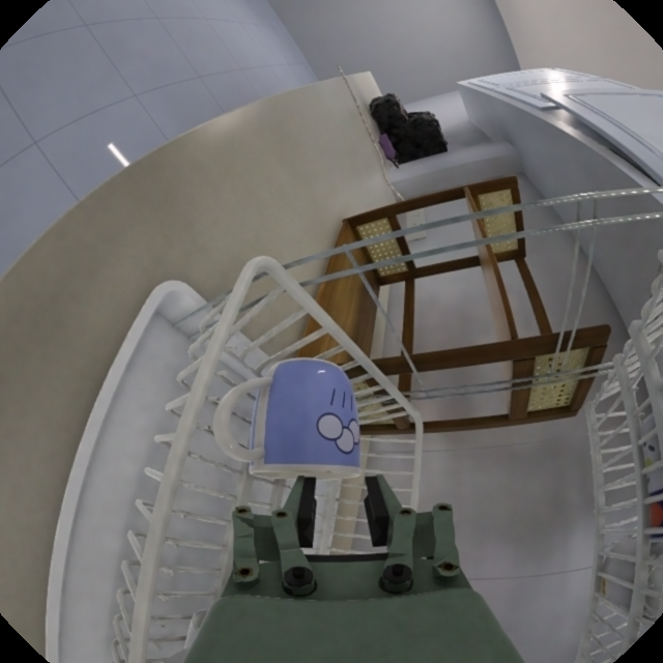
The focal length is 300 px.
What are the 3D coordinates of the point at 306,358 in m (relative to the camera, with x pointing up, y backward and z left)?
(-0.021, -0.226, 0.019)

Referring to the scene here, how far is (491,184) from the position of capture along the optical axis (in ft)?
1.537

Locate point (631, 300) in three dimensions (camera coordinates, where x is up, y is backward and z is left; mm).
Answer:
(61, -383, -600)

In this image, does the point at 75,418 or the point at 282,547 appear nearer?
the point at 282,547

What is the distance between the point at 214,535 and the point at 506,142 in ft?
5.161

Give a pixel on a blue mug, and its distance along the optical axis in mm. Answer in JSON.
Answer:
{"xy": [307, 415], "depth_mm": 192}

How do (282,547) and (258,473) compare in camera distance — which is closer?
(282,547)

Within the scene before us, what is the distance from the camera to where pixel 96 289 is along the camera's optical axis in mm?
178

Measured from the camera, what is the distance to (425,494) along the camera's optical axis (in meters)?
0.456

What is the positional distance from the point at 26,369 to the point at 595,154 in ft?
2.850

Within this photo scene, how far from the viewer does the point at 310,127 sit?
0.557m

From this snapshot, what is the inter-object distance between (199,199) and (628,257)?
2.376 feet

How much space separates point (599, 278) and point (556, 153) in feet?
1.187

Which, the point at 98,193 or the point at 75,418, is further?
the point at 98,193

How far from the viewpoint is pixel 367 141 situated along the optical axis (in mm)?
996

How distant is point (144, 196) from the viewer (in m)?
0.219

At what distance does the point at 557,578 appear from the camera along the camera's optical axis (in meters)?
0.247

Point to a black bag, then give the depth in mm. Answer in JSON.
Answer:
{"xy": [387, 119], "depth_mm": 1159}

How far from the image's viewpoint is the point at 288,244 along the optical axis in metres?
0.424
